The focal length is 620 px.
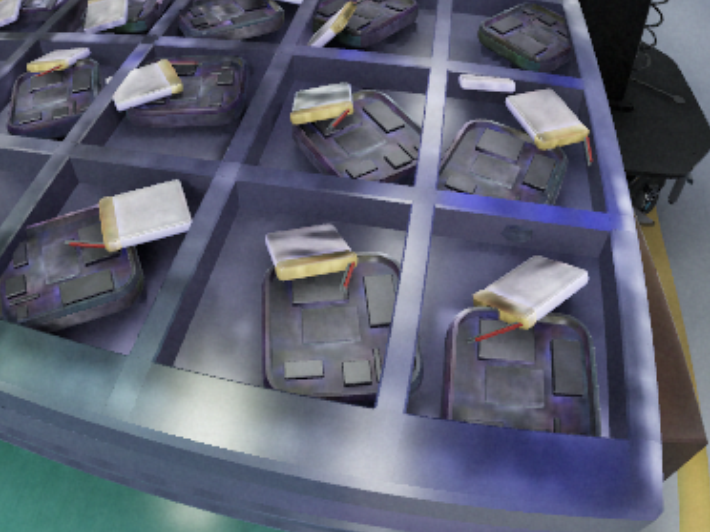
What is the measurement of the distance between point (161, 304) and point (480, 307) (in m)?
0.078

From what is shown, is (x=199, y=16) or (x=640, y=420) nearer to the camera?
(x=640, y=420)

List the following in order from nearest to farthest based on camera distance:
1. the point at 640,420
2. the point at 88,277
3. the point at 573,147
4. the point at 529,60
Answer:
the point at 640,420, the point at 88,277, the point at 573,147, the point at 529,60

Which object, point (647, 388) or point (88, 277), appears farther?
point (88, 277)

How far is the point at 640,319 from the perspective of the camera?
0.145 meters

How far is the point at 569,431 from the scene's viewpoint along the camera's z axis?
13.2 cm

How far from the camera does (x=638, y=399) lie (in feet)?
0.430

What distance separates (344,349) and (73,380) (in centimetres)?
6.3

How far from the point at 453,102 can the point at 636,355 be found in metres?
0.119

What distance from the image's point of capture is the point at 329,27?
21.7 cm

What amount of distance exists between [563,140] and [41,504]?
0.645 ft

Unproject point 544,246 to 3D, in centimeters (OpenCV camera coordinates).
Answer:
(5.5, -0.5, 17.4)

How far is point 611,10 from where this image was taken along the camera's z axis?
3.113 ft

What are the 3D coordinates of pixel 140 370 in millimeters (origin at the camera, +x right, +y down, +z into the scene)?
(-48, 25, 133)

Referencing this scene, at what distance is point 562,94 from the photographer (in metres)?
0.210

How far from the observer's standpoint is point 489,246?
0.175m

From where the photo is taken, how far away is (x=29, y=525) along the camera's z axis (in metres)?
0.154

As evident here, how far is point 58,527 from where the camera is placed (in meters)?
0.155

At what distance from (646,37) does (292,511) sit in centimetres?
204.5

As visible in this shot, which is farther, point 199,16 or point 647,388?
point 199,16

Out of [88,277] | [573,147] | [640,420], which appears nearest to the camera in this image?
[640,420]

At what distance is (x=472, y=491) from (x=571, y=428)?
3.0cm

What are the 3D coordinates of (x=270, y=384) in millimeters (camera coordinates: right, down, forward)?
(-19, 27, 136)
